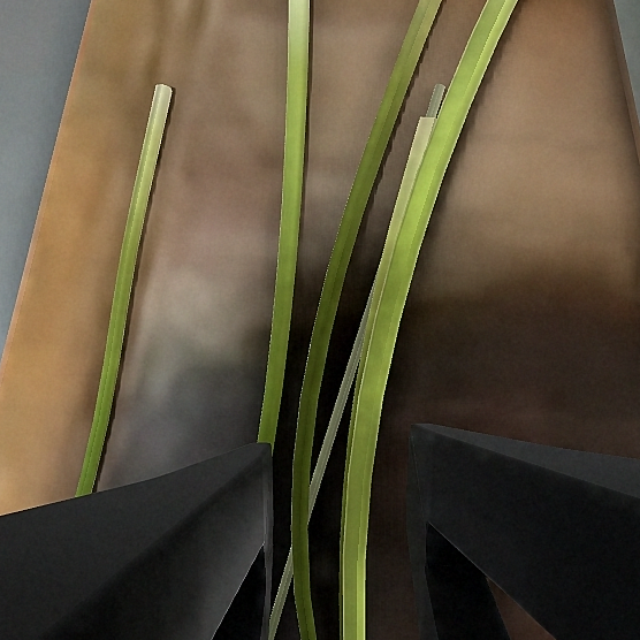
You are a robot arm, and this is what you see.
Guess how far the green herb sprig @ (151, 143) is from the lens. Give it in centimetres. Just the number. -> 10.5
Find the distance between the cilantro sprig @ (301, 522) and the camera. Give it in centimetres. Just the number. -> 9.4
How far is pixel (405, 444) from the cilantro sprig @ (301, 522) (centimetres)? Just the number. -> 1.9
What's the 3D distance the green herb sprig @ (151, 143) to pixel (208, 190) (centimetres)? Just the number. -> 1.1
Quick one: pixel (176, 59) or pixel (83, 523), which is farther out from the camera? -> pixel (176, 59)
